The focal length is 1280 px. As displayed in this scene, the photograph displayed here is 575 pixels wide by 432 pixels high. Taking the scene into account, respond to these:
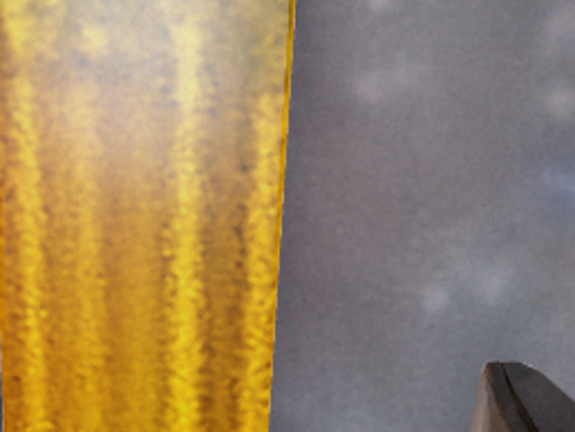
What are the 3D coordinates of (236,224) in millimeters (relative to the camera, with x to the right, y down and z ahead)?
(-4, 1, 105)

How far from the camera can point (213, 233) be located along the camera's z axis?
0.345 feet

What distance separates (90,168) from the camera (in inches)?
4.04

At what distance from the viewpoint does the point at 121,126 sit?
101 millimetres

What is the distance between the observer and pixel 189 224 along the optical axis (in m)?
0.105

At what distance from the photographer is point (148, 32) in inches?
3.84

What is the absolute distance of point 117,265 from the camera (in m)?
0.106

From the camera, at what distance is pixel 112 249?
0.106 m

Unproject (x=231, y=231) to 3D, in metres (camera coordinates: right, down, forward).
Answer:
(-0.005, 0.001, 0.105)

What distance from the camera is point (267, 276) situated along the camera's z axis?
0.351 ft

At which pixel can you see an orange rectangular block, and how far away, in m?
(88, 213), 0.104 m

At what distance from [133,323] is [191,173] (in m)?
0.015

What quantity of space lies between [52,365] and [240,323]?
17 millimetres
